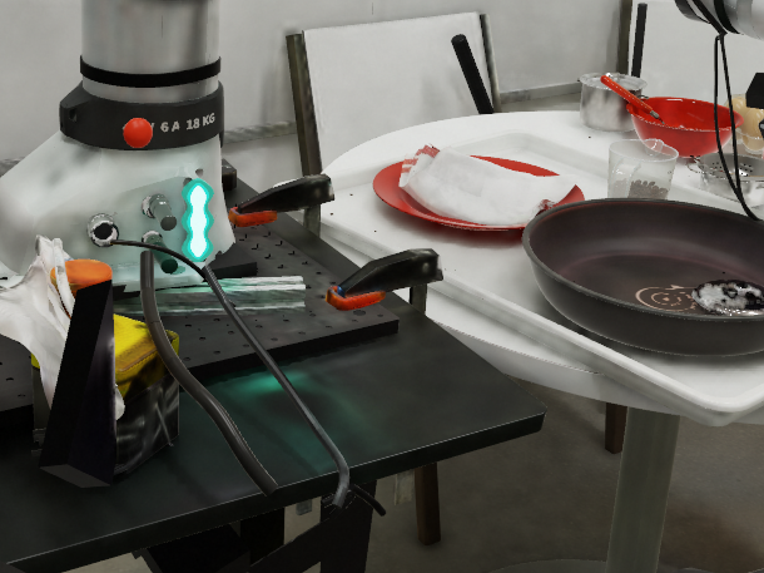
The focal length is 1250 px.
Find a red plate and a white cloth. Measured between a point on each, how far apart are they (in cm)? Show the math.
Red plate: pixel (391, 192), depth ≈ 151.0 cm
White cloth: pixel (490, 193), depth ≈ 149.7 cm
Difference across the image ≈ 11.9 cm
Depth difference = 151.0 - 149.7 = 1.3 cm
Distance = √(difference across the image² + depth difference²) = √(11.9² + 1.3²) = 12.0 cm
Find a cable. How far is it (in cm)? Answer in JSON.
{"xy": [214, 282], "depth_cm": 88.6}
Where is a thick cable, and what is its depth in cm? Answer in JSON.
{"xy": [223, 423], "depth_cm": 75.1}
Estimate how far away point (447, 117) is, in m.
2.46
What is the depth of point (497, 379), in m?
0.96
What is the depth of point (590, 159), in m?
1.65
